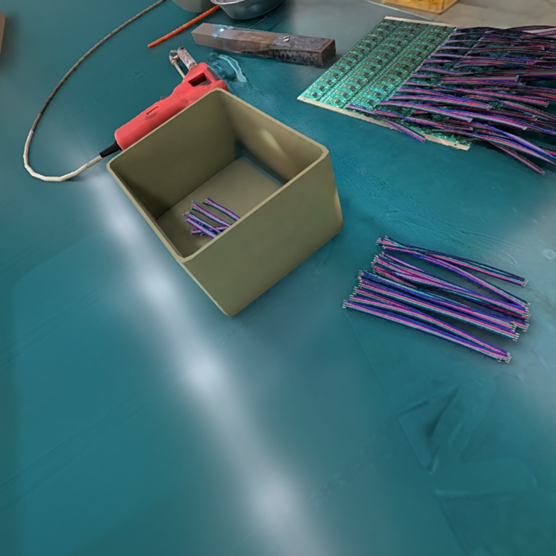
Jaw opening for the long rectangular bar @ (262, 45)? [mm] Tell me briefly.
=> About 33 millimeters.
If you stretched a string from the long rectangular bar @ (262, 45) straight to the soldering gun cord @ (27, 145), how long would it be? [mm] Tell me briefly.
=> Somewhere around 363 millimeters.
